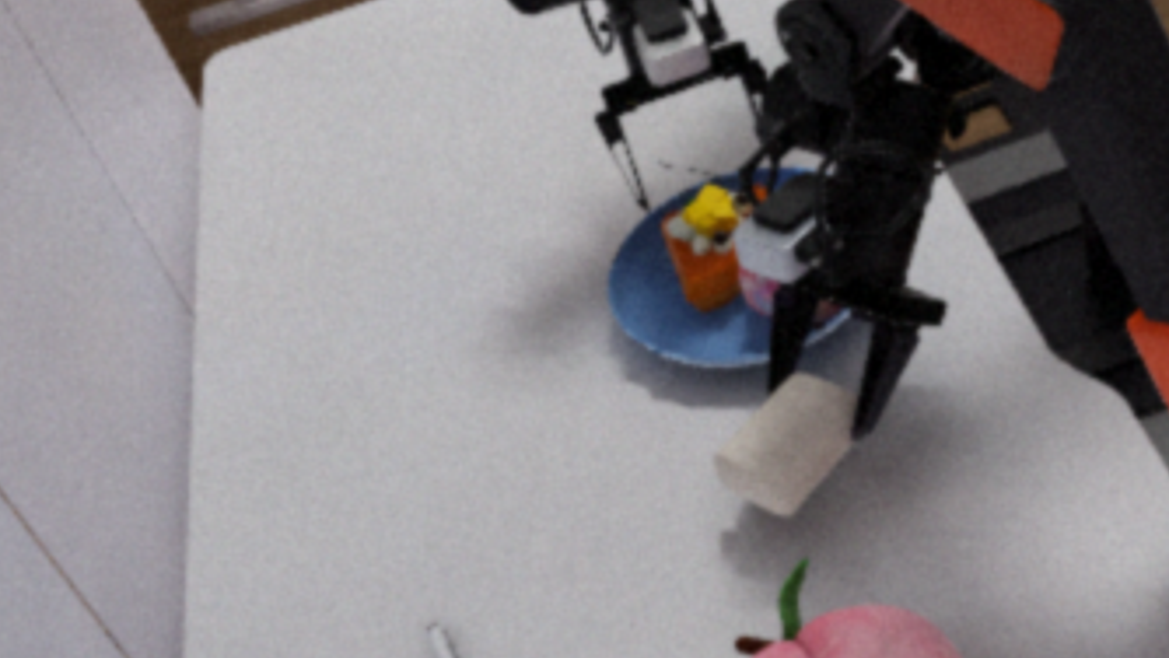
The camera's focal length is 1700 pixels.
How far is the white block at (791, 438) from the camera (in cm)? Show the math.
Real size ~ 8.7 cm
Edge pixels: (743, 496), (837, 385)
Size in pixels = sqrt((837 - 743)**2 + (496 - 385)**2) = 145 px
Depth = focal length * real size / size in pixels = 1700 * 8.7 / 145 = 102.0 cm
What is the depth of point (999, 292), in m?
1.13
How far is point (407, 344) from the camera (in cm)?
123.3
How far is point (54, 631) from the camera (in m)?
0.89
